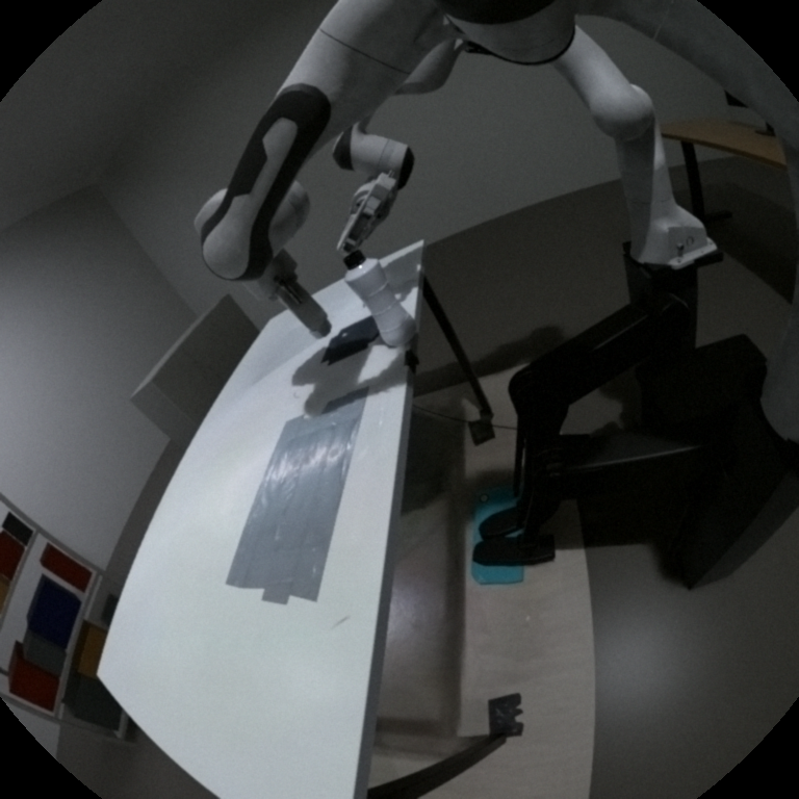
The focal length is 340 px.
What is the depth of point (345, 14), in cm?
15.8
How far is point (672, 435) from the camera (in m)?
0.439
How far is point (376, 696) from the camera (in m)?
0.231
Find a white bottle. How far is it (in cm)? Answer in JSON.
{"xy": [366, 281], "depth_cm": 52.3}
